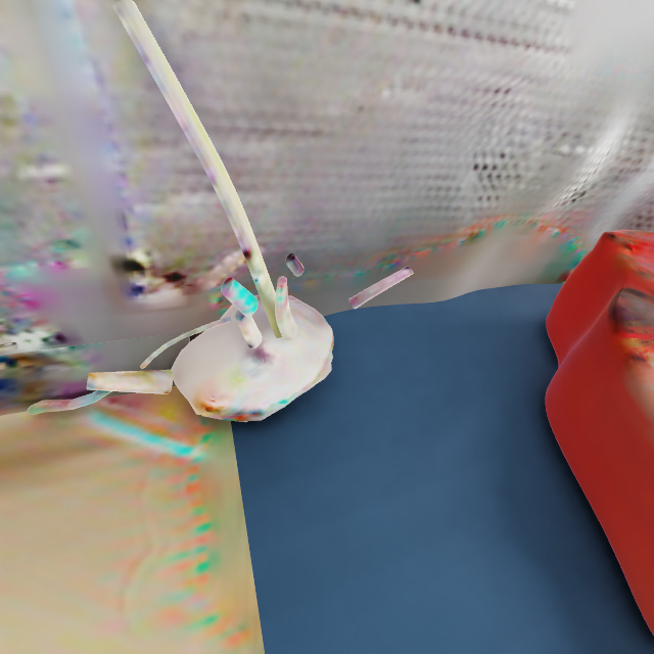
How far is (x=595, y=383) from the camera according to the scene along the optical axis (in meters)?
0.27

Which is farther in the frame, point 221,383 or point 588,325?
point 588,325

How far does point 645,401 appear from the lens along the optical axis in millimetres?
226

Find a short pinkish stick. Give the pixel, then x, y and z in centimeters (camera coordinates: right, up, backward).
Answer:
[366,294], at (2.9, 2.3, -26.6)

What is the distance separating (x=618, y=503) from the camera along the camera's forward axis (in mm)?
253

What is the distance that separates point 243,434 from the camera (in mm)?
281

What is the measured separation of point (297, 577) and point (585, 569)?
0.20m

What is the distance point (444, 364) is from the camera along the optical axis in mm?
362

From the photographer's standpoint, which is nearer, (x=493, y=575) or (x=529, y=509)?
(x=493, y=575)

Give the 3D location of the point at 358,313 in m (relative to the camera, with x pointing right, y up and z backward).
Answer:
(0.033, 0.015, -0.390)

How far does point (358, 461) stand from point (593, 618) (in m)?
0.18

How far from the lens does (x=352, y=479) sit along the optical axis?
0.892ft

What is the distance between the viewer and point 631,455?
0.24m

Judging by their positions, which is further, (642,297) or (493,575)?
(642,297)

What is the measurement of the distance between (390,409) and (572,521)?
0.517 feet

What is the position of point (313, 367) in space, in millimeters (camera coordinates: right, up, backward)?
(-10, -29, -266)

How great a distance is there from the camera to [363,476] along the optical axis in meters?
0.28

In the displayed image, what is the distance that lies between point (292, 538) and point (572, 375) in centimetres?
25.1

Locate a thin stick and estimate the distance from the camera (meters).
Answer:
[140,29], 0.165 meters
